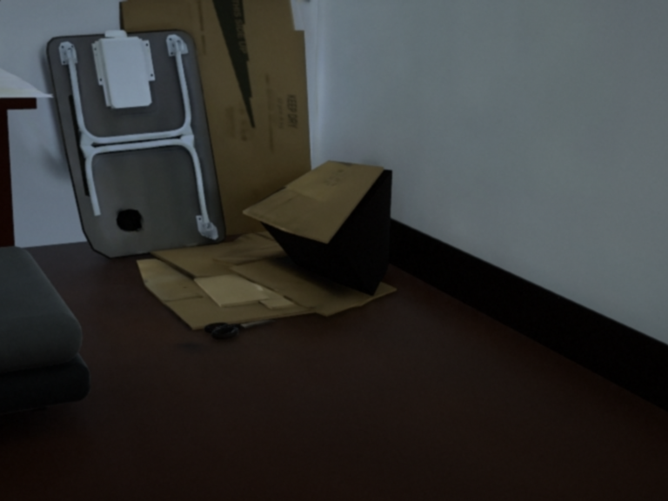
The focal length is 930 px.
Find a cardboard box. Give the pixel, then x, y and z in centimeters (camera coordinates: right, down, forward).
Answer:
(350,243), at (4.0, -1.8, 221.3)

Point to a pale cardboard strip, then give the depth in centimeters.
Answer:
(238, 287), 227.9 centimeters

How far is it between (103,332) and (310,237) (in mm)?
518

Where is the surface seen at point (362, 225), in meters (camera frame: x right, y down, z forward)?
(0.069, -0.061, 2.272)

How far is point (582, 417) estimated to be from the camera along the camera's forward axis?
171.1 centimetres

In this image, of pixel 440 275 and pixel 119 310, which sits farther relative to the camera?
pixel 440 275

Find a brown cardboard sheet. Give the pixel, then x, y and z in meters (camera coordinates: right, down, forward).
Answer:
(276,276), at (-0.148, 0.065, 2.365)

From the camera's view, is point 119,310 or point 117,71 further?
point 117,71

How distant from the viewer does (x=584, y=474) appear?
1510 millimetres

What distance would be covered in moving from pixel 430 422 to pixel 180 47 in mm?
1383

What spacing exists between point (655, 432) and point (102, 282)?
1348mm

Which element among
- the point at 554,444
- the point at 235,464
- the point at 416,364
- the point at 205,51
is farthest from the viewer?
the point at 205,51

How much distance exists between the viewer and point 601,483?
4.877ft

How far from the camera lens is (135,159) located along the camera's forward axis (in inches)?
99.58

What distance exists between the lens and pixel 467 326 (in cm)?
213.0

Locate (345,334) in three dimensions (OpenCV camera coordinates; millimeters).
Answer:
(26, 186, 2050)

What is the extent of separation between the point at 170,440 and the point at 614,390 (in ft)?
2.860

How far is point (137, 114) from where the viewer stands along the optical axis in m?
2.532

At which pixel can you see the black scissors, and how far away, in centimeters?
(211,328), 201.4 centimeters

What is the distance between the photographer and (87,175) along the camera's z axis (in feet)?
8.033

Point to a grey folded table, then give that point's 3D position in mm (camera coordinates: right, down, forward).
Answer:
(144,193), at (-519, -156, 2542)

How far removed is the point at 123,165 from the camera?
8.250 feet
